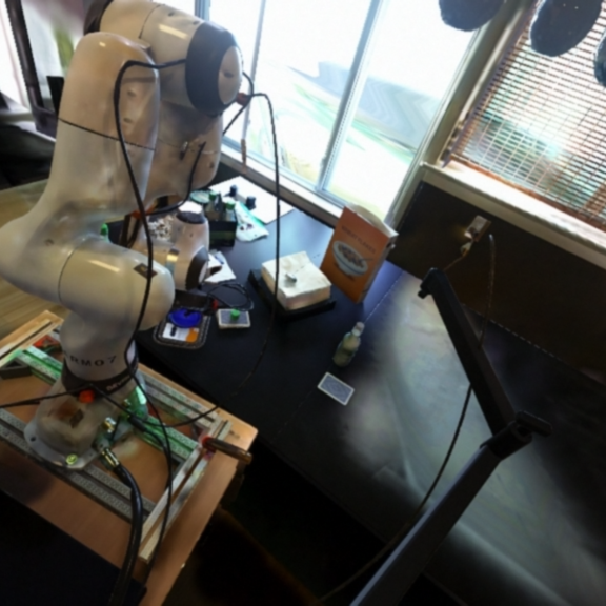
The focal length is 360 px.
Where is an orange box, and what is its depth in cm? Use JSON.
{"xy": [363, 254], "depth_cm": 117.3}
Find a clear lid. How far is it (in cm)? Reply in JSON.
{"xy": [182, 338], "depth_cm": 99.7}
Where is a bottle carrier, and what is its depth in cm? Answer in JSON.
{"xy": [225, 233], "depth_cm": 128.3}
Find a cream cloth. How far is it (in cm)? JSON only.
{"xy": [288, 264], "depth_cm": 118.7}
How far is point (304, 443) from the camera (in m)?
0.87
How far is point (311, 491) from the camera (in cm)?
108.7
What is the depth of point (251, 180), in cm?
240.4
